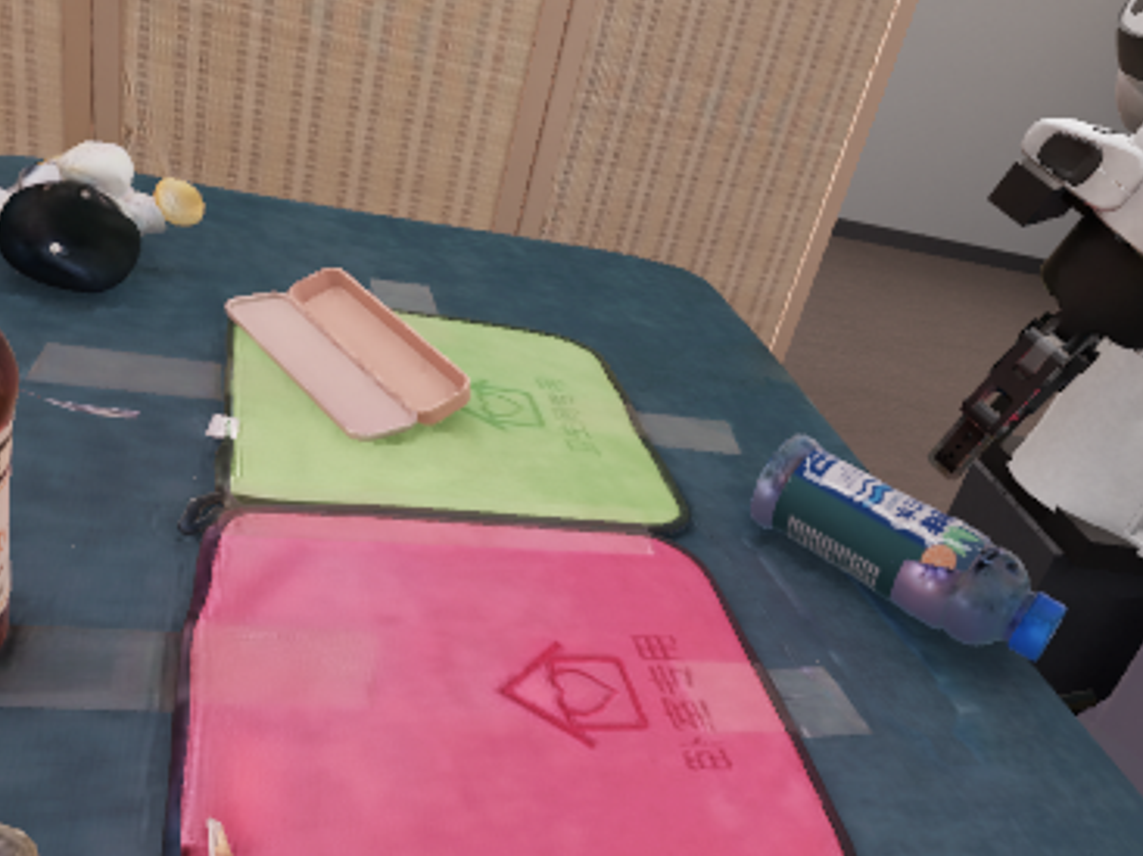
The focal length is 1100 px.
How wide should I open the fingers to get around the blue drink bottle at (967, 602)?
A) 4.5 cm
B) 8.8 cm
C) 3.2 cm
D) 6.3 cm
D
